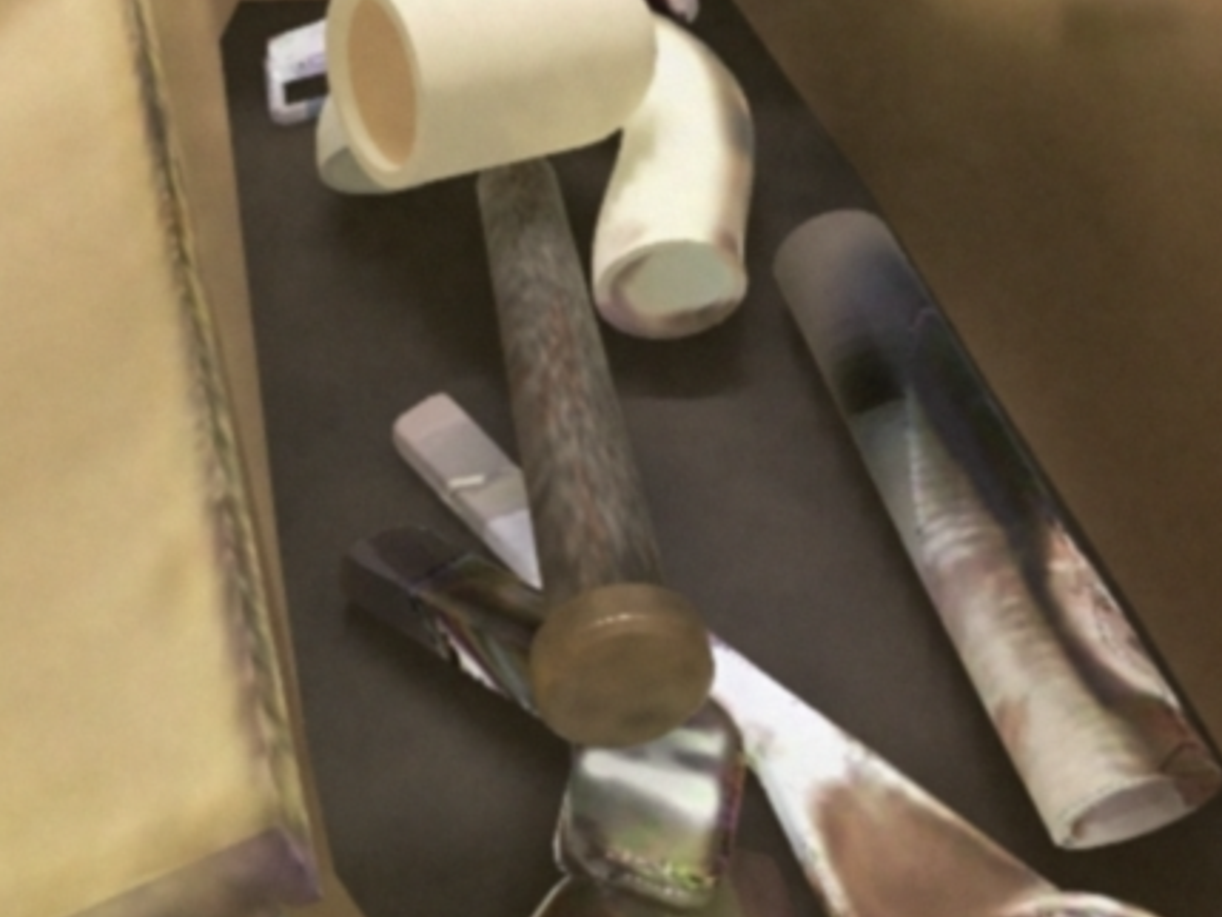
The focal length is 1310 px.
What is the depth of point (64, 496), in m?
0.07
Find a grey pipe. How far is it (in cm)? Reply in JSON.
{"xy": [1009, 599], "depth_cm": 18.9}
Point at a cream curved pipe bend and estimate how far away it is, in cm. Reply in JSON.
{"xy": [679, 220], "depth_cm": 23.9}
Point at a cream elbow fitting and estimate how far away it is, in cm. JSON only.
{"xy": [425, 52], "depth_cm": 22.0}
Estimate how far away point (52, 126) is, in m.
0.09
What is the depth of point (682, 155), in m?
0.26
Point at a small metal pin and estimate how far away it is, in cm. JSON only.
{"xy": [599, 630], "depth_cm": 15.3}
